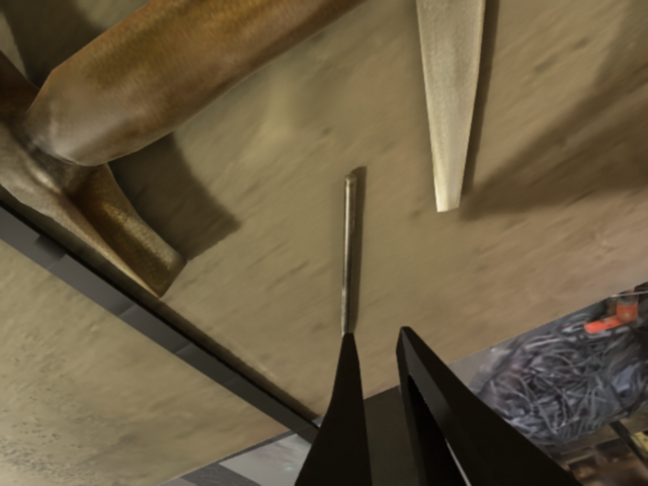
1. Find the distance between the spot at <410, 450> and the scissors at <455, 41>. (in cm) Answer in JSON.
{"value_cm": 44.1}
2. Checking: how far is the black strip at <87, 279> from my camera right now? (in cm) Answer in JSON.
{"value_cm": 13.6}
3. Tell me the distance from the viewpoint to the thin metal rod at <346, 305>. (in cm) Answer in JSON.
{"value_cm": 14.7}
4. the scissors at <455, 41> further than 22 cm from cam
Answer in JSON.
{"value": false}
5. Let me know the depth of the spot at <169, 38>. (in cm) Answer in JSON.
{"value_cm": 7.1}
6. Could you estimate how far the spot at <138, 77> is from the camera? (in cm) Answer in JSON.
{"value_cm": 7.5}
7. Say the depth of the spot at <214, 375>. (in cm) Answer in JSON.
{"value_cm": 17.4}
